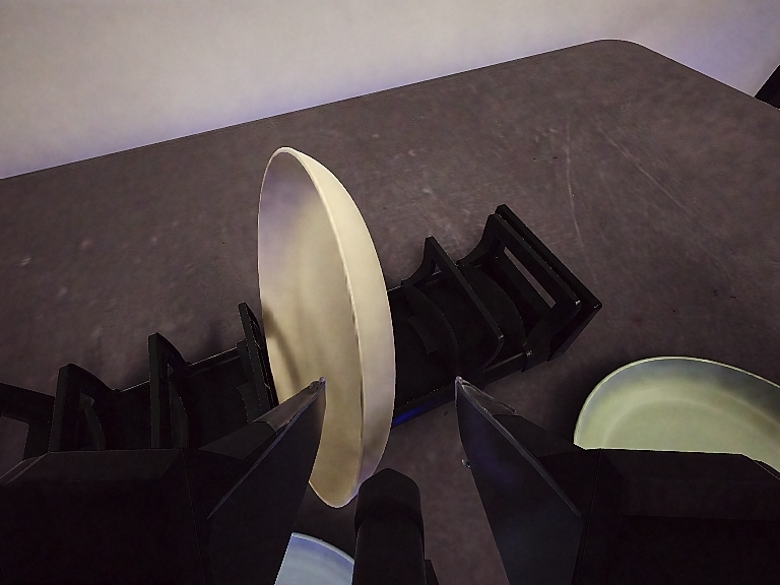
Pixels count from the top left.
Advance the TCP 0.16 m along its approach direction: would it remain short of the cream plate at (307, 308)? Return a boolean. false
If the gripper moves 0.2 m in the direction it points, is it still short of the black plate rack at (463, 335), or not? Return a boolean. false
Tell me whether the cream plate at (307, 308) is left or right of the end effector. left
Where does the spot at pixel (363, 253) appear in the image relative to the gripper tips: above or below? above
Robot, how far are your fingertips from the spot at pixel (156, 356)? 0.178 m
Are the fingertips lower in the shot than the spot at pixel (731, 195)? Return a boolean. true
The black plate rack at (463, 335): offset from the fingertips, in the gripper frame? right 0.064 m; down 0.041 m; forward 0.160 m
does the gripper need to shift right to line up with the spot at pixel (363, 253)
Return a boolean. false
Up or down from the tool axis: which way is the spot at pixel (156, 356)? down
